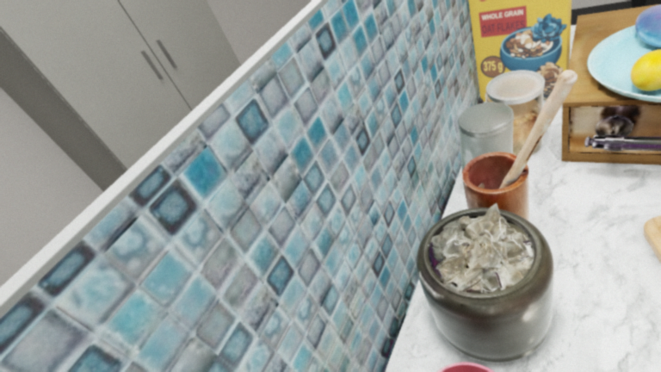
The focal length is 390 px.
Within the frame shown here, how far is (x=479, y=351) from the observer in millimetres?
509

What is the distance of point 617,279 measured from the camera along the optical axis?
549 millimetres

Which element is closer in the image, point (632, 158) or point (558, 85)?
point (558, 85)

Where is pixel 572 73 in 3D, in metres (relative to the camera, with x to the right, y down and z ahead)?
(0.265, -0.123, 0.424)

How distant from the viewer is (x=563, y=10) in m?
0.745

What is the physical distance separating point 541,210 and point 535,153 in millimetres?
154

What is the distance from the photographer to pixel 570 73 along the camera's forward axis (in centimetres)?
42.4

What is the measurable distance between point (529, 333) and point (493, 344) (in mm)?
45

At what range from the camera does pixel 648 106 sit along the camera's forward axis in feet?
1.979

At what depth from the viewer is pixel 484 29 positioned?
84.0cm

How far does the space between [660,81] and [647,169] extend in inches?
6.51

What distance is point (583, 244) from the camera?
23.77 inches

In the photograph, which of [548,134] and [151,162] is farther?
[548,134]

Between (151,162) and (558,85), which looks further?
(558,85)

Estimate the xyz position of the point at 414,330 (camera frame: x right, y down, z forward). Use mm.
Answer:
(129, 222, 598)

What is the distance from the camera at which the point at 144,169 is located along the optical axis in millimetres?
261

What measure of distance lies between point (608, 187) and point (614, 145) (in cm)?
8.5
